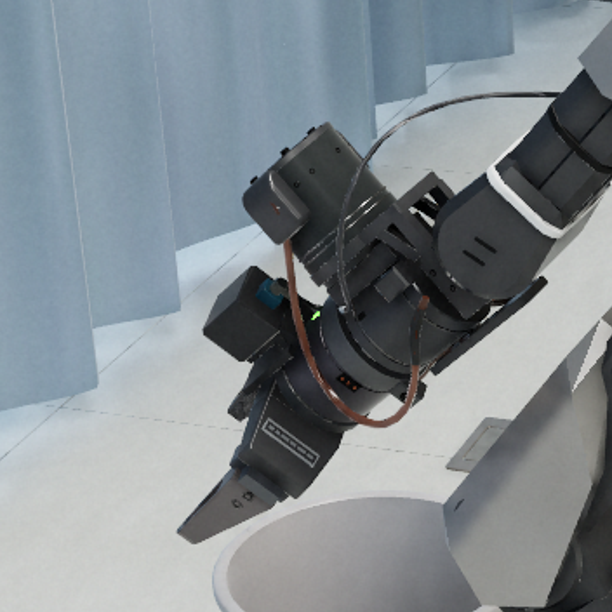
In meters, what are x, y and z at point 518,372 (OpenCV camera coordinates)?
(0.237, 0.074, 2.511)

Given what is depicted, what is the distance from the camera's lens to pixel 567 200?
3.380 feet

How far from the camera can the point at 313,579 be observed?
178.4 centimetres

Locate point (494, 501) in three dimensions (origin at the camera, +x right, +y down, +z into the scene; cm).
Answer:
(9.3, 9.7, 111.4)

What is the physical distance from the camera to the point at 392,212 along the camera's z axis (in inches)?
43.02

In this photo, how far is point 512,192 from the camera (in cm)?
103.6

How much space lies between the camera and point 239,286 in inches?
45.66

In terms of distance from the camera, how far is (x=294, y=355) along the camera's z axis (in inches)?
45.72

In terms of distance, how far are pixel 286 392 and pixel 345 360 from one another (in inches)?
1.77

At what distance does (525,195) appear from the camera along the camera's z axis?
3.398ft

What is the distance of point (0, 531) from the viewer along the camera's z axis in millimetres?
2267

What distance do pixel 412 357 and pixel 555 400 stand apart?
71 mm

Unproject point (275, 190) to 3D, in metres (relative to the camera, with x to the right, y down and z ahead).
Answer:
(-0.015, -0.056, 1.105)

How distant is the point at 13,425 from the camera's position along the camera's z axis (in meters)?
2.49
